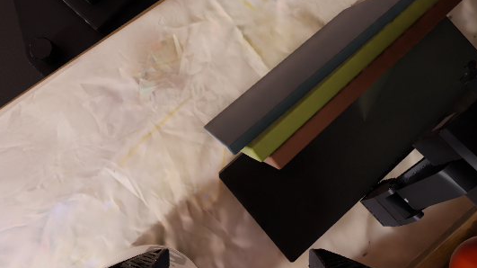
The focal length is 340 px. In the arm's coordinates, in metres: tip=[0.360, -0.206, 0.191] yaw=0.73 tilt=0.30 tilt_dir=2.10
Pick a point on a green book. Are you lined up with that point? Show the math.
Green book: pixel (262, 146)
Where the gripper would land: (226, 202)
Gap right in the image ~ 0.019 m
Gap up in the image ~ 0.051 m
Image right, in the arm's axes = (cos(yaw), sin(yaw)) = (cos(0.73), sin(0.73)) = (0.745, 0.667)
Image up, in the arm's axes = (-sin(yaw), cos(yaw)) = (-0.667, 0.745)
Move = gap right * image right + gap up * image up = 0.019 * (0.745, 0.667) + 0.051 * (-0.667, 0.745) = (-0.020, 0.051) m
Target = tip + move = (0.360, -0.206) + (-0.020, 0.051) = (0.340, -0.155) m
Length of the move = sqrt((-0.020)**2 + 0.051**2) = 0.055 m
Lined up (within 0.02 m)? 0.055 >= 0.02, so no
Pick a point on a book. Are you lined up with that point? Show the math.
Book: pixel (318, 50)
Where the gripper would land: (226, 202)
Gap right in the image ~ 0.075 m
Gap up in the image ~ 0.135 m
Image right, in the arm's axes = (cos(yaw), sin(yaw)) = (cos(0.73), sin(0.73)) = (0.745, 0.667)
Image up, in the arm's axes = (-sin(yaw), cos(yaw)) = (-0.667, 0.745)
Move = gap right * image right + gap up * image up = 0.075 * (0.745, 0.667) + 0.135 * (-0.667, 0.745) = (-0.034, 0.151) m
Target = tip + move = (0.360, -0.206) + (-0.034, 0.151) = (0.326, -0.055) m
Length of the move = sqrt((-0.034)**2 + 0.151**2) = 0.155 m
Lined up (within 0.02 m)? 0.155 >= 0.02, so no
